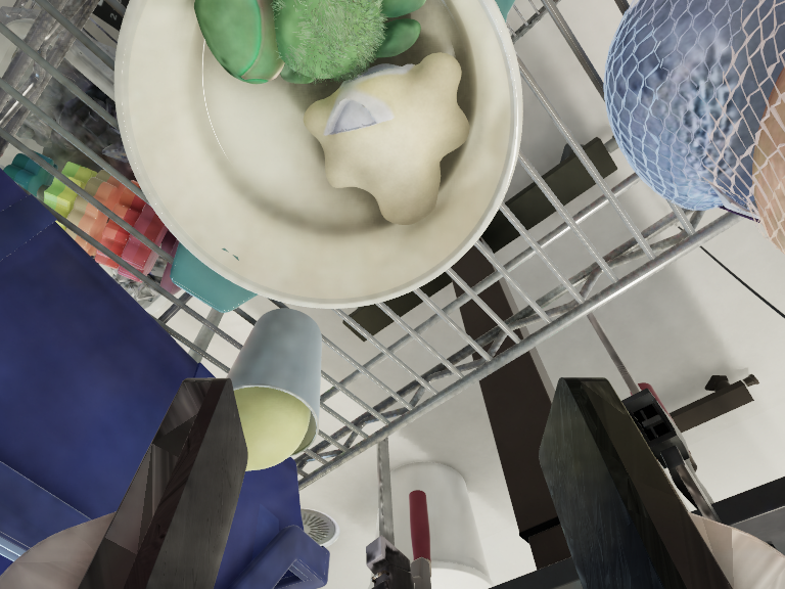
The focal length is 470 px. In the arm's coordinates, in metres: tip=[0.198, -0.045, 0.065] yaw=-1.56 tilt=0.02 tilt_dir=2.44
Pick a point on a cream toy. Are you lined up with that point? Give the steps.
Cream toy: pixel (369, 112)
Going straight down, the gripper lands at: (387, 182)
Offset right in the picture: about -0.007 m
Offset up in the picture: about 0.028 m
Picture right, in the arm's axes = (cos(yaw), sin(yaw)) = (cos(-1.56), sin(-1.56)) = (0.011, -1.000)
Picture up, in the arm's axes = (-sin(yaw), cos(yaw)) = (1.000, 0.011)
Move = offset right * picture right + offset up * picture up = -0.007 * (0.011, -1.000) + 0.028 * (1.000, 0.011) = (0.028, 0.007) m
Goal = tip + move = (0.198, -0.045) + (0.028, 0.007) = (0.226, -0.038) m
Distance to move = sqrt(0.028^2 + 0.007^2) = 0.029 m
Lined up (within 0.02 m)? 0.029 >= 0.02, so no
